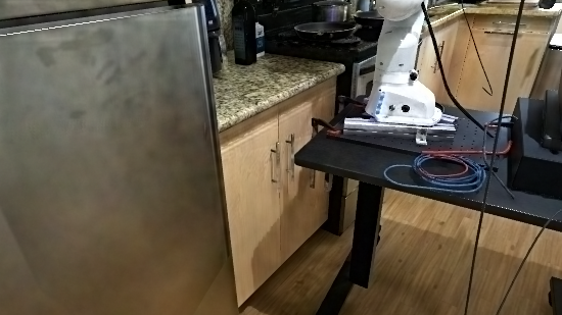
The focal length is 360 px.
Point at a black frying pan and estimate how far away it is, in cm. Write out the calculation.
Position in the image: (334, 29)
Endpoints: (296, 31), (353, 31)
Size in the image = 353 - 296 = 57 px
True size ≈ 24.7 cm
Distance from the camera = focal length · true size / size in the image = 360 · 24.7 / 57 = 156.0 cm
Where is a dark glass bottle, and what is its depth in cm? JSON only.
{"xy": [241, 23], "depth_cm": 141.2}
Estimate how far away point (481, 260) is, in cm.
172.1
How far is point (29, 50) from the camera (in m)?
0.46
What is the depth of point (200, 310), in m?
0.90
